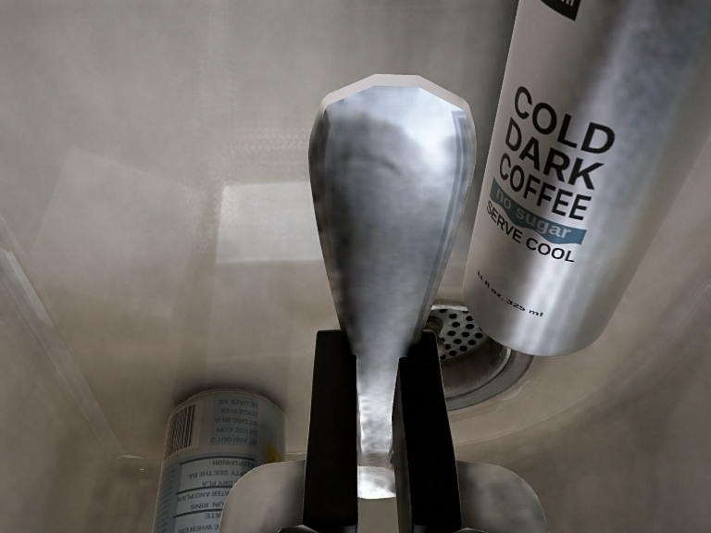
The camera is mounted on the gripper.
Operator: What's the as-the-crow-flies distance from pixel x=441, y=242 to the metal spoon at x=380, y=250? In mm, please.
Robot: about 8 mm
Operator: Distance to pixel x=12, y=446 exceeds distance to the metal spoon at x=380, y=250 by how much? In mm, please.
Robot: about 187 mm
Operator: Which is further off, pixel x=127, y=453 or pixel x=146, y=308?
Robot: pixel x=127, y=453
